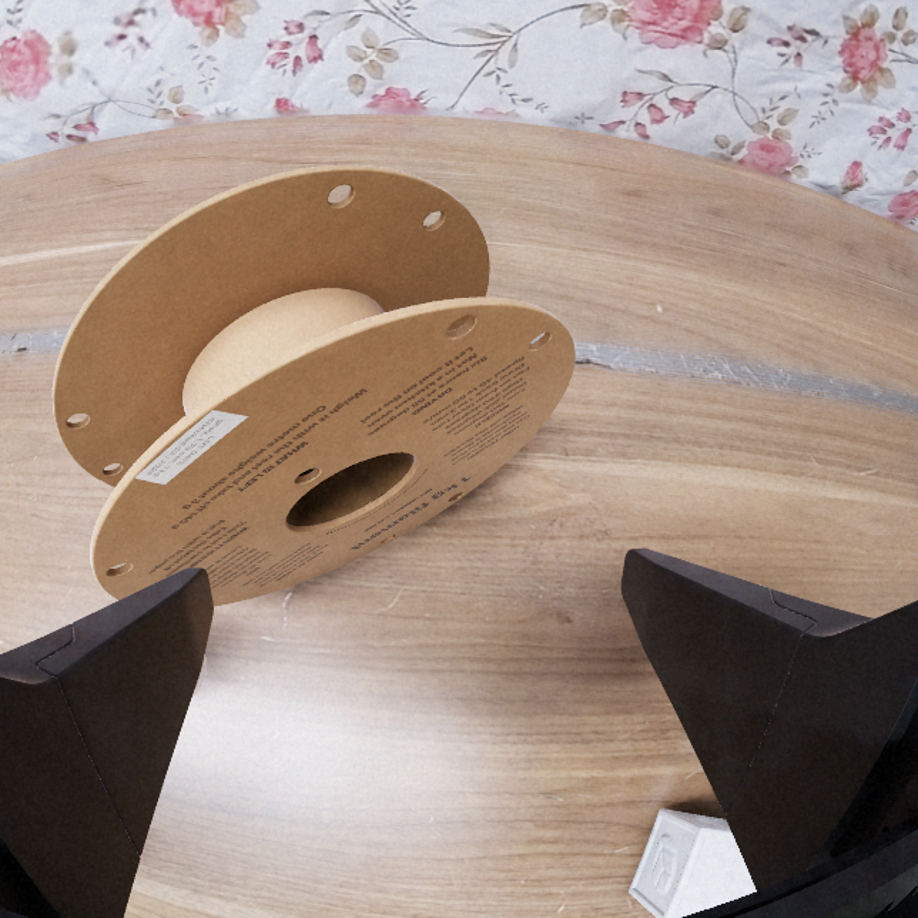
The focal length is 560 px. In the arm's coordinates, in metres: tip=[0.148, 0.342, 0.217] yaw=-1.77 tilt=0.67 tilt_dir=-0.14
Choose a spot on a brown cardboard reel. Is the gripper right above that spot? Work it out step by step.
Brown cardboard reel: at (290, 415)
Going straight down, the gripper lands at: (415, 643)
Gap right in the picture ≈ -0.031 m
Gap up in the picture ≈ 0.047 m
Picture right, in the arm's axes = (cos(yaw), sin(yaw)) = (cos(-1.77), sin(-1.77)) = (-0.198, -0.980)
Picture up, in the arm's axes = (-sin(yaw), cos(yaw)) = (0.980, -0.198)
Move = gap right × picture right + gap up × picture up = -0.031 × (-0.198, -0.980) + 0.047 × (0.980, -0.198) = (0.052, 0.021) m
New position = tip + move = (0.148, 0.342) + (0.052, 0.021) = (0.200, 0.363) m
Length of the move = √(0.052² + 0.021²) = 0.056 m
Lined up (within 0.02 m)? 0.056 ≥ 0.02, so no
